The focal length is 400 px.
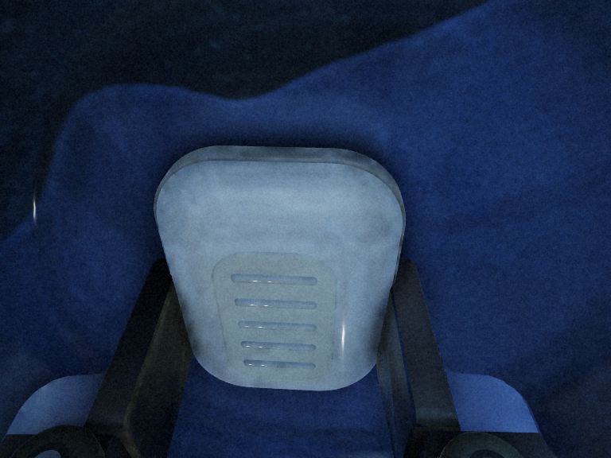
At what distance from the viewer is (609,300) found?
0.093m

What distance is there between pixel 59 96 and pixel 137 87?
12mm

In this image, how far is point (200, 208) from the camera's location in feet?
0.212

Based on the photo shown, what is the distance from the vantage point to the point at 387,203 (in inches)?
2.60

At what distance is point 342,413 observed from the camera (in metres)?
0.127

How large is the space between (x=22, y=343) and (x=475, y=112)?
106 mm

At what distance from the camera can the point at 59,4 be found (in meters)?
0.051

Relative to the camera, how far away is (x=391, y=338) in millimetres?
75

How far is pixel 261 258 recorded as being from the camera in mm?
67

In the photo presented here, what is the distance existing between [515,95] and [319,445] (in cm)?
11.4

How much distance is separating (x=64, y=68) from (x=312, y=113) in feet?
0.133

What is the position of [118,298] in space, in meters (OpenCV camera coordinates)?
(-0.047, 0.017, 0.101)

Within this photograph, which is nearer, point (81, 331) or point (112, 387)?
point (112, 387)

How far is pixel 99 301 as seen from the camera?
10.0cm

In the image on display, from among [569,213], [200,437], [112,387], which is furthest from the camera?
[200,437]

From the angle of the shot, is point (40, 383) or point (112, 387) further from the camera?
point (40, 383)

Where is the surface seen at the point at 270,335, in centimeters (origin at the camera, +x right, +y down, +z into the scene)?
(-0.7, 2.1, 7.8)
